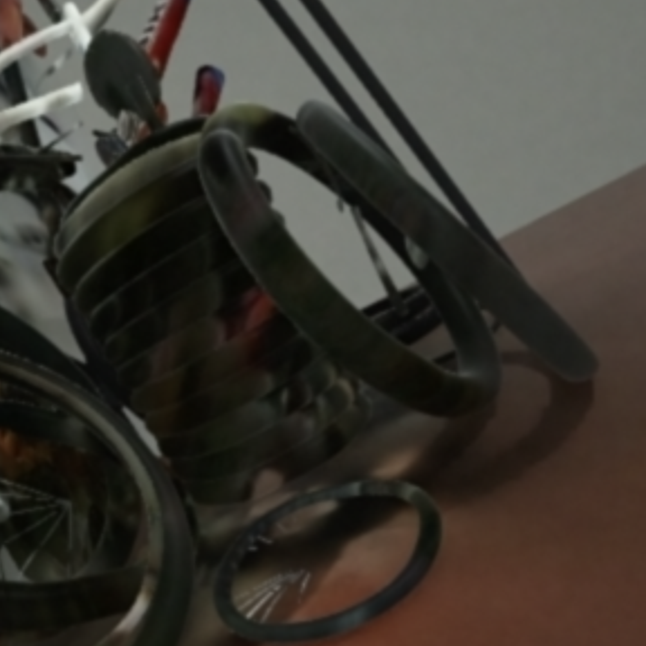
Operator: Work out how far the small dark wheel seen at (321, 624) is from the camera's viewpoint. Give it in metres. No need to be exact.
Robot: 0.44 metres
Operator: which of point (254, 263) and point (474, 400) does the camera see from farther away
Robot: Point (474, 400)
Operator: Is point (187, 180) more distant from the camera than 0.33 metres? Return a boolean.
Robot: True
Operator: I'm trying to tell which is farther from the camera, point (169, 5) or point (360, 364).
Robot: Point (169, 5)
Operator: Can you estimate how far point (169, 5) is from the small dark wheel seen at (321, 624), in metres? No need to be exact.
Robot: 1.04 metres
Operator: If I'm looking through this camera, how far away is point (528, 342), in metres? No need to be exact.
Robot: 0.64 metres
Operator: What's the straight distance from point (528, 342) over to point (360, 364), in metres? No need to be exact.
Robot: 0.17 metres
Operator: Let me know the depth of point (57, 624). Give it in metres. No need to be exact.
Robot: 0.49 metres
